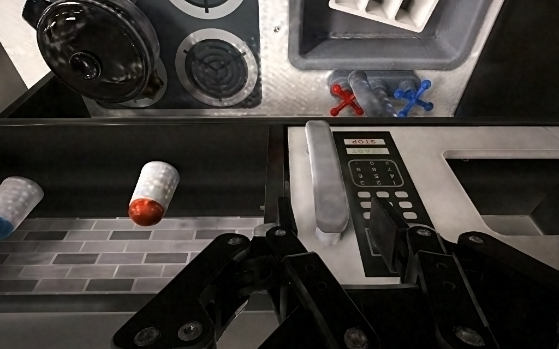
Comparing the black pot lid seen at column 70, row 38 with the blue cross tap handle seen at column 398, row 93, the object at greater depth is the blue cross tap handle.
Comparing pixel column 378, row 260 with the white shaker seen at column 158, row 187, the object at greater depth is the white shaker seen at column 158, row 187.
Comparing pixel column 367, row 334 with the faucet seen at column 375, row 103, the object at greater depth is the faucet seen at column 375, row 103.
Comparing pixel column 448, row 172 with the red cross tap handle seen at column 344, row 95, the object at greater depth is the red cross tap handle seen at column 344, row 95.
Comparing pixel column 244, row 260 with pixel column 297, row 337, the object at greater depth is pixel column 244, row 260.
